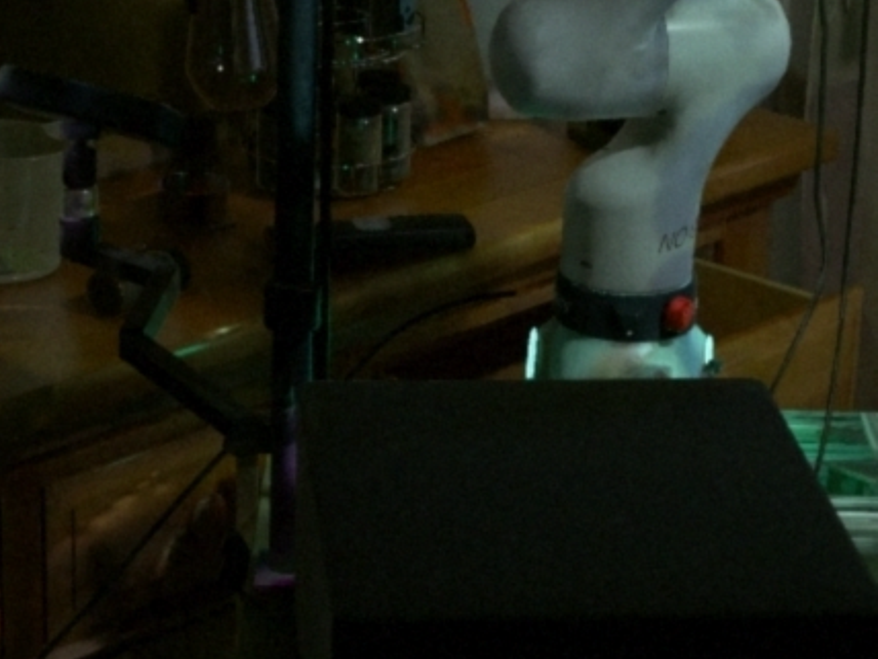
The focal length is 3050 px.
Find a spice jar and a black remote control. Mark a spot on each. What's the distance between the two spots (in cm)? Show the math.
Spice jar: pixel (362, 144), depth ≈ 295.2 cm
Black remote control: pixel (423, 233), depth ≈ 283.7 cm
Gap in the image plane ≈ 10.5 cm
Depth gap = 295.2 − 283.7 = 11.5 cm
Total distance = √(gap in the image plane² + depth gap²) = √(10.5² + 11.5²) = 15.6 cm
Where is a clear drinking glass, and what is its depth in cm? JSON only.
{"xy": [226, 29], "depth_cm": 274.0}
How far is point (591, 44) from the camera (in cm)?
240.5
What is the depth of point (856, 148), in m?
2.49
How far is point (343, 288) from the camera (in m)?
2.76
